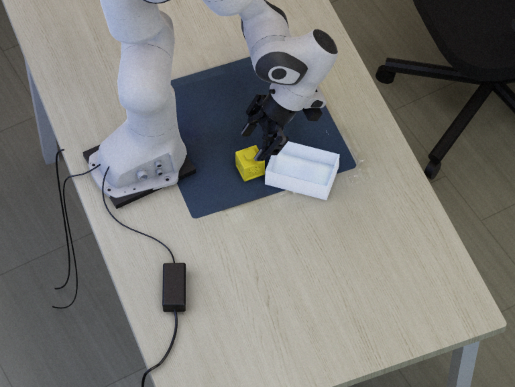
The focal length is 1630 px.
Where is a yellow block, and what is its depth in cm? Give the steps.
Pixel: (249, 170)
Edges: (245, 148), (255, 177)
Size in pixels = √((255 - 245)² + (177 - 148)²) = 31 px
Real size ≈ 7.2 cm
Distance from the camera = focal length × real size / size in pixels = 1630 × 7.2 / 31 = 378.6 cm
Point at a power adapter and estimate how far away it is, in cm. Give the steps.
Pixel: (178, 277)
Edges: (162, 287), (186, 287)
Size in pixels = 186 - 162 = 24 px
Real size ≈ 5.2 cm
Distance from the camera = focal length × real size / size in pixels = 1630 × 5.2 / 24 = 353.2 cm
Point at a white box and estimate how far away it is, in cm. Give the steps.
Pixel: (290, 167)
Edges: (269, 160), (334, 177)
Size in pixels = √((334 - 269)² + (177 - 160)²) = 67 px
Real size ≈ 15.3 cm
Distance from the camera = focal length × real size / size in pixels = 1630 × 15.3 / 67 = 372.2 cm
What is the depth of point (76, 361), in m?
4.292
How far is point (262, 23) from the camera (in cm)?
346.8
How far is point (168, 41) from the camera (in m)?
3.456
